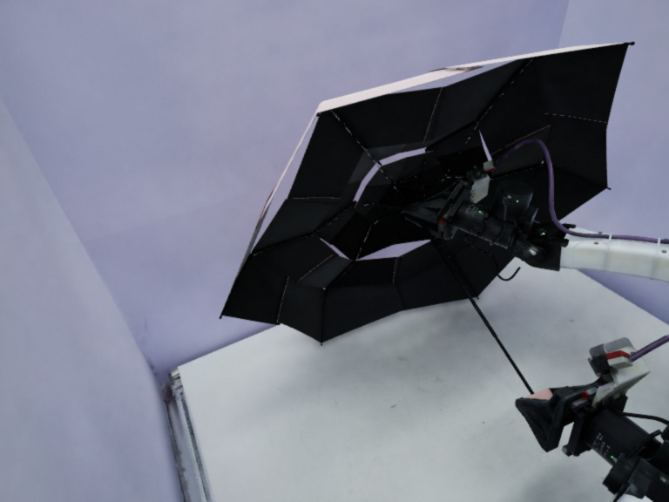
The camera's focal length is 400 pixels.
1. Does the gap between the lens and the spot at (244, 276) exceed 34 cm? (Y/N)
Y
2. Does the gap between the lens and the spot at (246, 120) exceed 190 cm? (Y/N)
N
3. Does the gap between the lens and the spot at (244, 151) exceed 200 cm? (Y/N)
N
4. Does the gap between the lens and the umbrella located at (352, 136) exceed 44 cm? (Y/N)
Y
